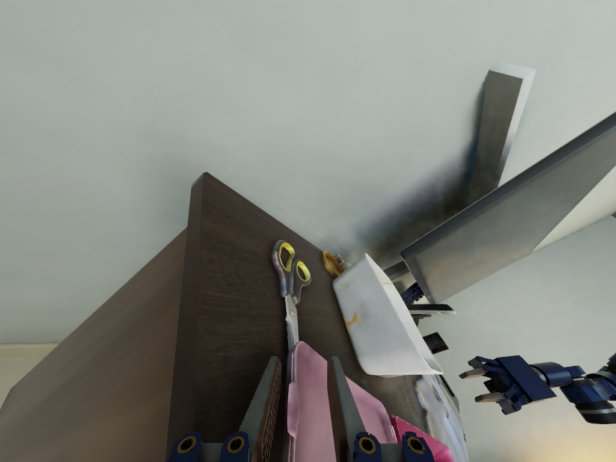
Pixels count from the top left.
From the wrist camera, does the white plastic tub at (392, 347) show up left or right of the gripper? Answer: Right
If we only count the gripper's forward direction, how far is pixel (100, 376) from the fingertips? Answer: 108 millimeters
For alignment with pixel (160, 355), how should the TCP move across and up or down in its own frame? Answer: Left 141 millimeters / down 22 millimeters
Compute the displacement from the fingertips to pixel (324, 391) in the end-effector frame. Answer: Right 16 millimeters / down 37 millimeters / forward 33 millimeters
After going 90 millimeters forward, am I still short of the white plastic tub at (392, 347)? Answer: Yes
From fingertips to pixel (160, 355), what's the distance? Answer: 154 millimeters
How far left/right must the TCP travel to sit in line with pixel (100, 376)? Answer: Left 252 millimeters
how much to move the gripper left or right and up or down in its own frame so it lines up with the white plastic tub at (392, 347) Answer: Right 110 millimeters / down 49 millimeters
